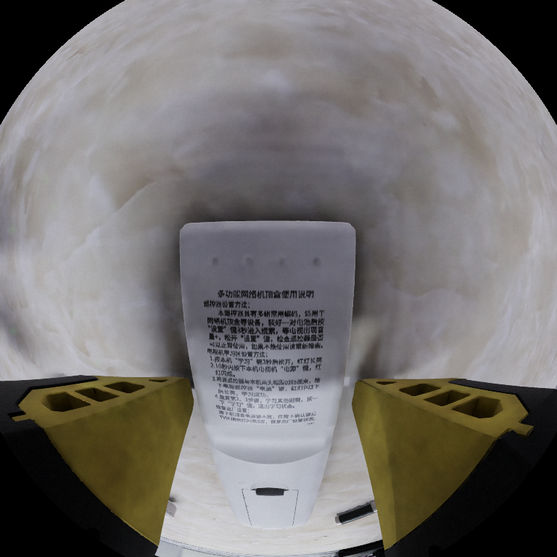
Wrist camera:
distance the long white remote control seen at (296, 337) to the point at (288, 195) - 1.7 in
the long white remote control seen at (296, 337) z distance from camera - 2.2 in
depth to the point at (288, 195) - 2.7 in
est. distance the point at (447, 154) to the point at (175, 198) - 4.4 in
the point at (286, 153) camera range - 2.6 in
